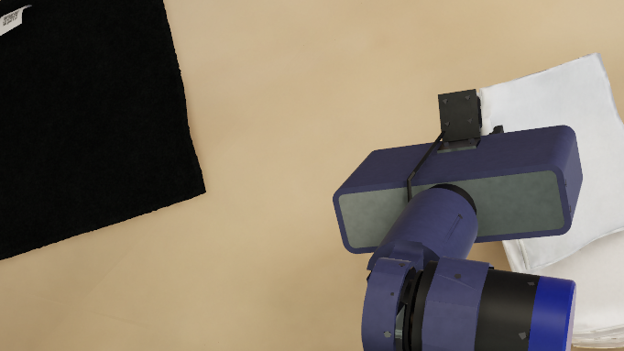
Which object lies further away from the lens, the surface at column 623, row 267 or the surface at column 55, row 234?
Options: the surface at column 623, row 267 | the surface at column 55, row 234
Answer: the surface at column 55, row 234
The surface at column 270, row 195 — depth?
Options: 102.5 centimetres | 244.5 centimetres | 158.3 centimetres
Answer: 102.5 centimetres
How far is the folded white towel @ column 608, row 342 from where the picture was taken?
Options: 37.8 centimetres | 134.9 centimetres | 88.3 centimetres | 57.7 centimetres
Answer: 88.3 centimetres
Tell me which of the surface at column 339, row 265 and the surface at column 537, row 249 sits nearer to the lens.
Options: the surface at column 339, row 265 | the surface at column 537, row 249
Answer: the surface at column 537, row 249
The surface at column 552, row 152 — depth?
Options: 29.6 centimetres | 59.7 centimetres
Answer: 59.7 centimetres
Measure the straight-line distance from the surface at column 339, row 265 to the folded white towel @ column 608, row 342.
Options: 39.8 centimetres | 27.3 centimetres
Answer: 27.3 centimetres
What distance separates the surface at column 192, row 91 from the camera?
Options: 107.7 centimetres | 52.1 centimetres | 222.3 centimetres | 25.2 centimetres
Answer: 107.7 centimetres
